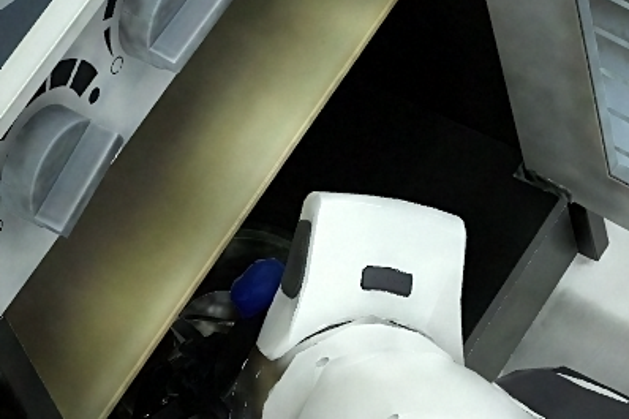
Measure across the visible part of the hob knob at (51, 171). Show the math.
Actual span ≈ 3.9 cm
Opposite edges: (26, 221), (82, 115)
Span in pixels = sqrt((82 - 26)^2 + (221 - 115)^2) = 120 px
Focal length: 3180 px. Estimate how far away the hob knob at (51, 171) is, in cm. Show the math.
Depth = focal length * actual span / span in pixels = 3180 * 3.9 / 120 = 103.3 cm
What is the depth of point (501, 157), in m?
1.476
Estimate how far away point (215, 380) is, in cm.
130.1
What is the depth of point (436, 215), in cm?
124.3
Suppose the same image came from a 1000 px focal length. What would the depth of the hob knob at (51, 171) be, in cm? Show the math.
Depth = focal length * actual span / span in pixels = 1000 * 3.9 / 120 = 32.5 cm
